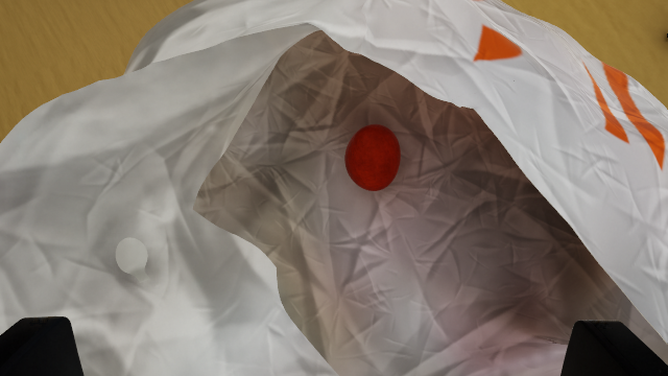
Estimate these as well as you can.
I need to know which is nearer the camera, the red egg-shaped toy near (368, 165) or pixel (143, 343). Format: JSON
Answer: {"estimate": "pixel (143, 343)"}
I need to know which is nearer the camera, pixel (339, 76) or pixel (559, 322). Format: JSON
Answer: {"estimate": "pixel (559, 322)"}
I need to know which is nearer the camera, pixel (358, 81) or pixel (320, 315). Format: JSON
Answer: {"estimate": "pixel (320, 315)"}
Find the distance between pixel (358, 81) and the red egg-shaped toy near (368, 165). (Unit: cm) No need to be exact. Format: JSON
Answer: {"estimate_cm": 10}
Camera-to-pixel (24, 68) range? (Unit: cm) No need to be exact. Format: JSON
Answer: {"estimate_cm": 32}
